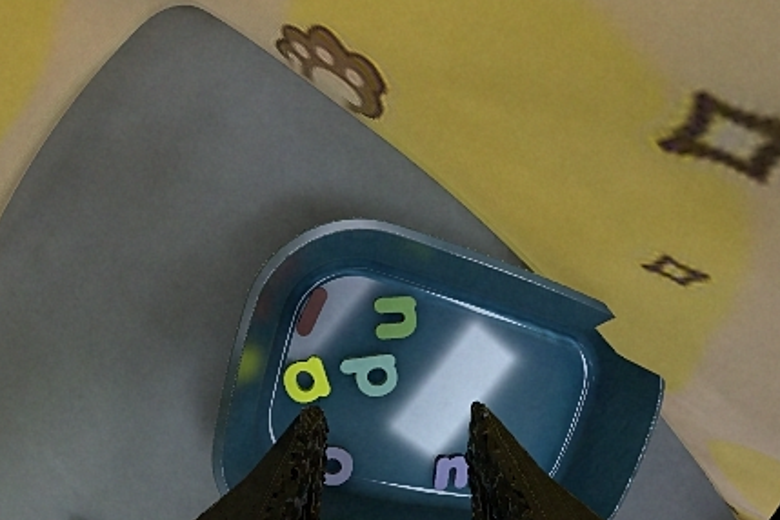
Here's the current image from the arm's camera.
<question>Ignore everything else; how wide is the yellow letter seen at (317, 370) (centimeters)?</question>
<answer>2.4</answer>
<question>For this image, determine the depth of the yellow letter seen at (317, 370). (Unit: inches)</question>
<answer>8.6</answer>
